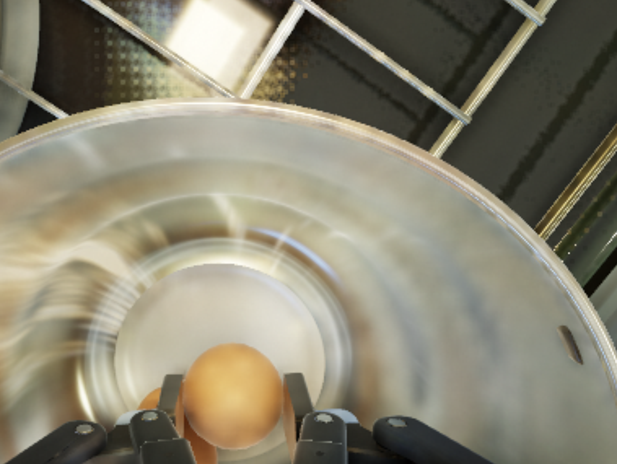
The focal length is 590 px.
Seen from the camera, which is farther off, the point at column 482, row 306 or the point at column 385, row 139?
It would be the point at column 482, row 306.
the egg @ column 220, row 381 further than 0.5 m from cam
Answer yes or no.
No.
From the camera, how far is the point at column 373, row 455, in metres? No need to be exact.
The point at column 373, row 455 sits about 0.16 m away.
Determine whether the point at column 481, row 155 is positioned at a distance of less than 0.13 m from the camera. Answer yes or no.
No.
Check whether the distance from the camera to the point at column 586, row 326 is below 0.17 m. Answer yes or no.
Yes.
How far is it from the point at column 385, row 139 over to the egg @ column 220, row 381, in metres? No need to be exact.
Approximately 0.10 m.
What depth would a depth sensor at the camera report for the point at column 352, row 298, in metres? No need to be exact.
About 0.24 m.
